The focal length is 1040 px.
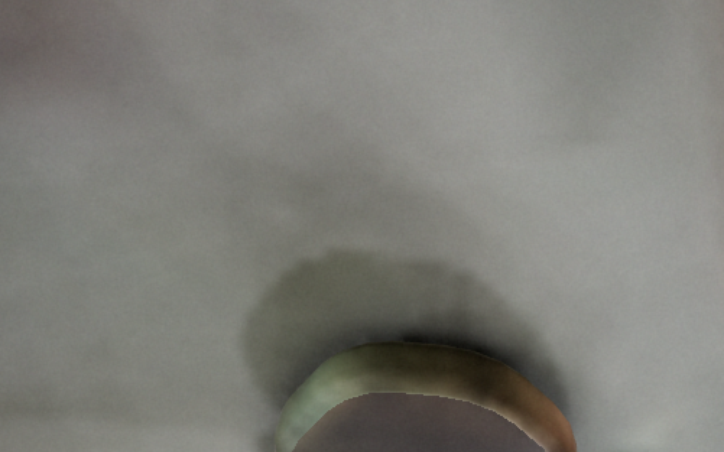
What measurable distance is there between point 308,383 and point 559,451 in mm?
26

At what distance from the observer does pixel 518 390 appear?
10.2cm

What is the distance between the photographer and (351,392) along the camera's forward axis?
0.332 feet

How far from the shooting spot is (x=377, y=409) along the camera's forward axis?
10.2 centimetres

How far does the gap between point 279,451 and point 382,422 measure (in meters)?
0.012

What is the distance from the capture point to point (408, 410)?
0.102 m

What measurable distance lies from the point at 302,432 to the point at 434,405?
0.046 feet

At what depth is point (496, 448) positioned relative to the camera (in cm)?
10.5

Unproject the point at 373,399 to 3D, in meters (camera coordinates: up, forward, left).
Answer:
(-0.017, 0.101, -0.001)

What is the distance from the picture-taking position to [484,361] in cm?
10.3

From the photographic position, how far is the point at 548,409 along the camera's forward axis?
0.344 feet

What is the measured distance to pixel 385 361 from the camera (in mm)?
101

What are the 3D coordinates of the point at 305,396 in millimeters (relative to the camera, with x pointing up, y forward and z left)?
(-17, 105, 6)

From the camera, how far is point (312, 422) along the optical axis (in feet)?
0.343

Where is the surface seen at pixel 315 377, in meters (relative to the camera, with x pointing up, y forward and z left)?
(-0.015, 0.105, 0.005)
